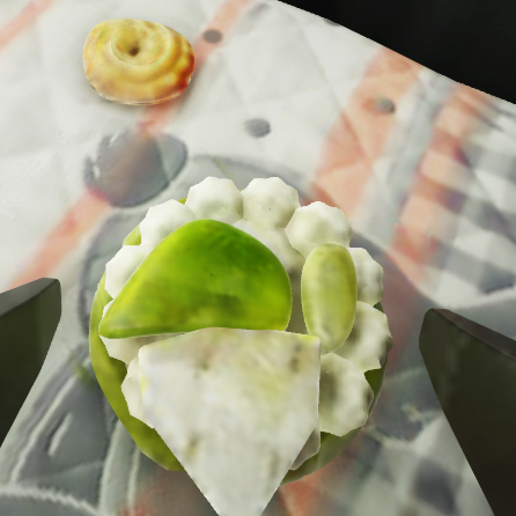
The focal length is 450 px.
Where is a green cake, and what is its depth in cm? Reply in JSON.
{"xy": [240, 295], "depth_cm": 8.0}
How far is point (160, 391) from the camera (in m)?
0.07
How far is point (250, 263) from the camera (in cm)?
8.4
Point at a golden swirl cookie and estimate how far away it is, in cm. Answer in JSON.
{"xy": [120, 72], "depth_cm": 16.2}
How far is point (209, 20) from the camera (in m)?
0.18
